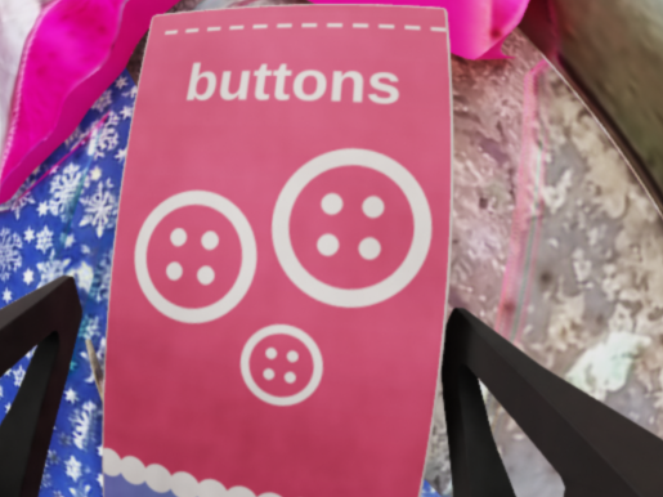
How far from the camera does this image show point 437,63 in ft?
0.35

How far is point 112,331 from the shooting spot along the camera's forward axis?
4.38 inches

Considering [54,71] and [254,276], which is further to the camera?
[54,71]

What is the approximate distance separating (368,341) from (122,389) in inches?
2.65

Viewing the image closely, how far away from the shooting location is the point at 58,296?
92 mm

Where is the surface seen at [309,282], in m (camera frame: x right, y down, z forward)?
(-0.005, 0.008, 0.107)

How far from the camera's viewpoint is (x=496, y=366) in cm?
9.1

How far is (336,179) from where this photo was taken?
0.354ft

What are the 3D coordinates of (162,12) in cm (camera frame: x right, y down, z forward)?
(-7.7, -11.1, 18.0)

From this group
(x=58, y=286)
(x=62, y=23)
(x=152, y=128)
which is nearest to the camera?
(x=58, y=286)

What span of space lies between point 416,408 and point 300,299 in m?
0.04

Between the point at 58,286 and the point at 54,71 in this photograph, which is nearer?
the point at 58,286

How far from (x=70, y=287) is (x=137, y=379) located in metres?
0.03

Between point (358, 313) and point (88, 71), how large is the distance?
0.15 meters

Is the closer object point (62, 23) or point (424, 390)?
point (424, 390)

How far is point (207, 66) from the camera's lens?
0.12 meters

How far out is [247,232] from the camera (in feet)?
0.36

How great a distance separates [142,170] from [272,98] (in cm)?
4.1

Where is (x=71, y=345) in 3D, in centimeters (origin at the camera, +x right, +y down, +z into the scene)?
(-6.6, 2.6, 10.0)

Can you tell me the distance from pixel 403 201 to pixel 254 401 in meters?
0.06

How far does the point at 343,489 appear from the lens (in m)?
0.10

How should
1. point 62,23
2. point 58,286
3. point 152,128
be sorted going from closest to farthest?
1. point 58,286
2. point 152,128
3. point 62,23

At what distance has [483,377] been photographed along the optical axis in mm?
95
